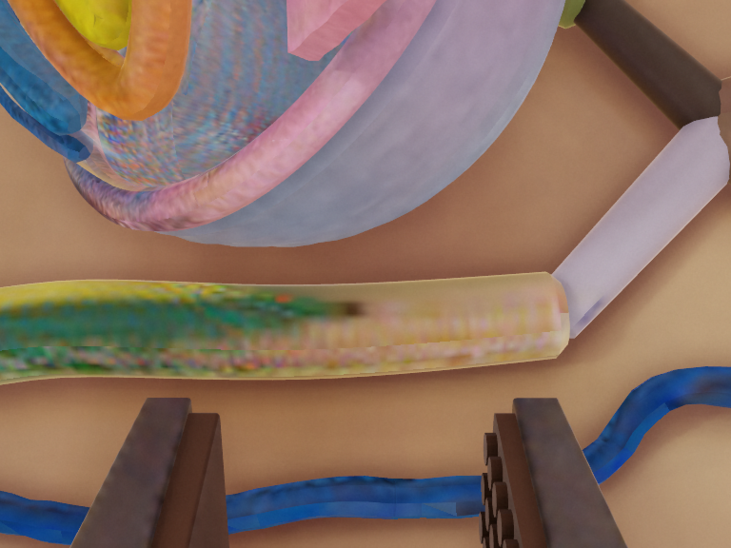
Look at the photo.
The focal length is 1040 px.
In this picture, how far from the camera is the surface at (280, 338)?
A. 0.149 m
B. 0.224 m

A

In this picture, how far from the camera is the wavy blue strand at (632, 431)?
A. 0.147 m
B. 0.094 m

A

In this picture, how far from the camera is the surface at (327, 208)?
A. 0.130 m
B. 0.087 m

A

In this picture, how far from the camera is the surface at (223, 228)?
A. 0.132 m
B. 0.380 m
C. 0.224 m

A

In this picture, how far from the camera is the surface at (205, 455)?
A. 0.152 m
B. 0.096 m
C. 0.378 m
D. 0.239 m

B

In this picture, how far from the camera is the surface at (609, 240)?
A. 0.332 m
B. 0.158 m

B

